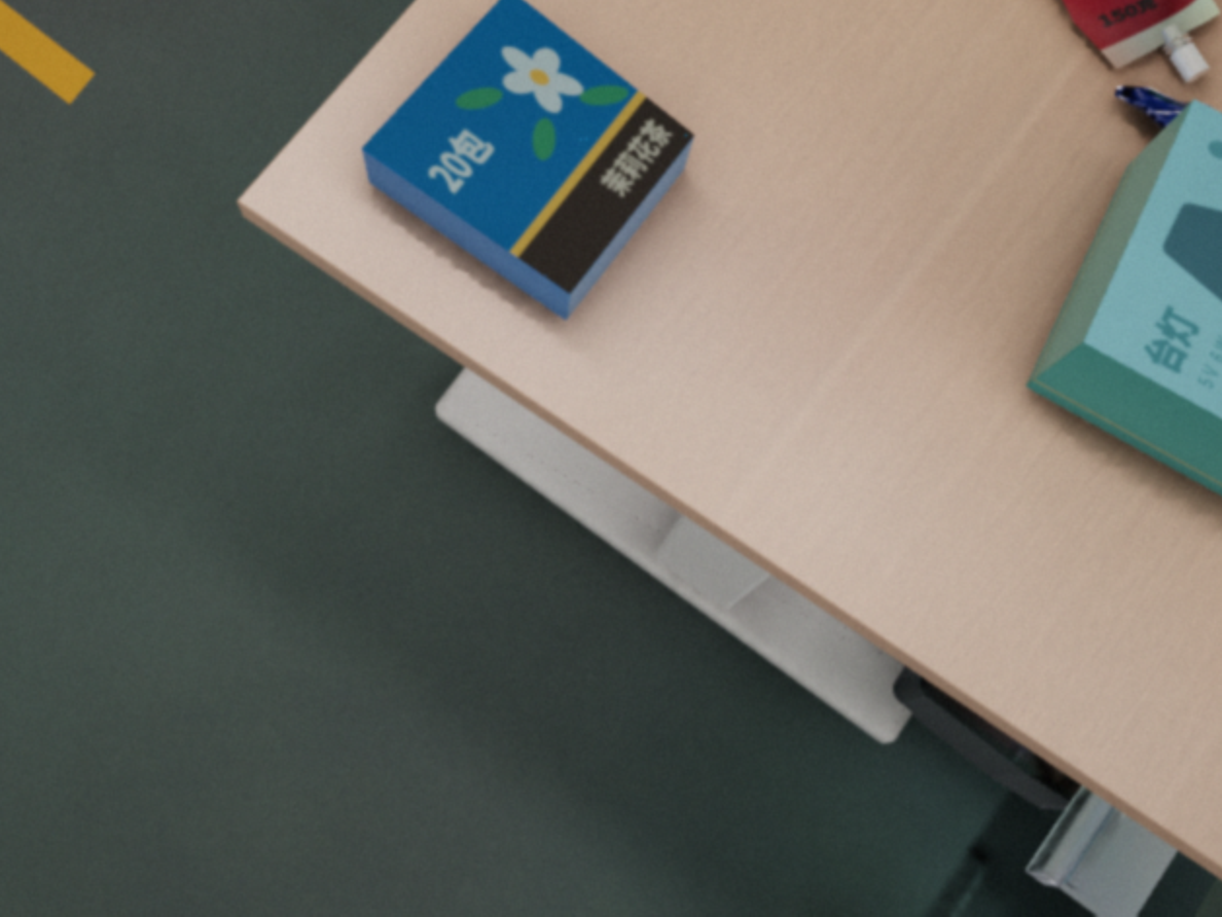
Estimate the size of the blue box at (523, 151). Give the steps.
Actual size ≈ 14.3 cm
Edges: (428, 76), (632, 236)
Size in the image = √((632 - 428)² + (236 - 76)²) = 259 px
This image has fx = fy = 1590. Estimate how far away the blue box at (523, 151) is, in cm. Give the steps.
Depth = focal length × actual size / size in the image = 1590 × 14.3 / 259 = 87.8 cm
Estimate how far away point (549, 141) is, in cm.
86.9
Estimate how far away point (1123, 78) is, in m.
0.936
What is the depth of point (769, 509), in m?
0.868
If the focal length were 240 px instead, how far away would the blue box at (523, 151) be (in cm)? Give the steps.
Depth = focal length × actual size / size in the image = 240 × 14.3 / 259 = 13.3 cm
